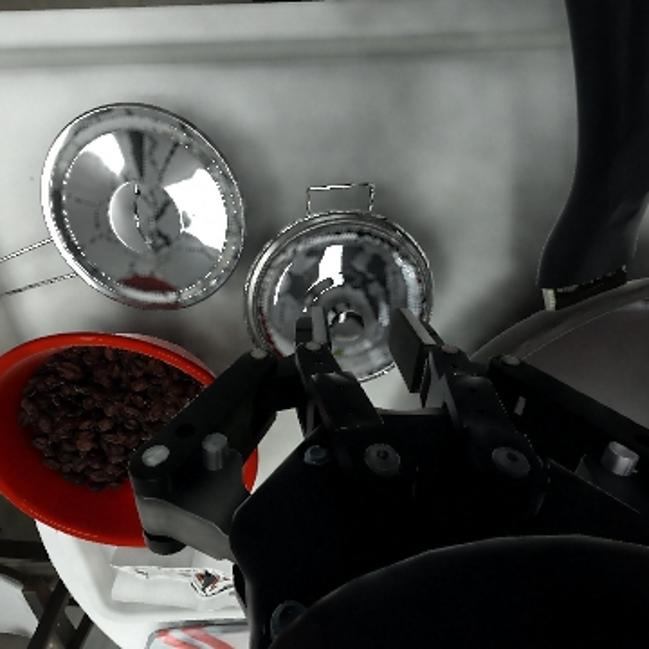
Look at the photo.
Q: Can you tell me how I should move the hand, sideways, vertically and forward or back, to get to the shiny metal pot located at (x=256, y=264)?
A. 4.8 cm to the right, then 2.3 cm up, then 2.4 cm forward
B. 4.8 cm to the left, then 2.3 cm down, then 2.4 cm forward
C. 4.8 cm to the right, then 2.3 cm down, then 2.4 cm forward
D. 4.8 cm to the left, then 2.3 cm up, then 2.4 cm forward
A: D.
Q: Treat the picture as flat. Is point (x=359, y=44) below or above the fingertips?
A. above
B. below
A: A.
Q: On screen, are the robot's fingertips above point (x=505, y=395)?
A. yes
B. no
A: A.
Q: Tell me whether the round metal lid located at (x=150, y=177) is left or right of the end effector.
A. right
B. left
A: B.
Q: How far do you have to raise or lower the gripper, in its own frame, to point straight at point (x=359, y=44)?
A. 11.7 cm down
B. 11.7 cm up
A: B.
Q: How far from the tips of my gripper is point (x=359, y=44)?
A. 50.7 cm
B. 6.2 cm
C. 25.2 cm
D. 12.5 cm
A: D.
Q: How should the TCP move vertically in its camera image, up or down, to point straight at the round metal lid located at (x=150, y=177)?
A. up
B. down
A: A.
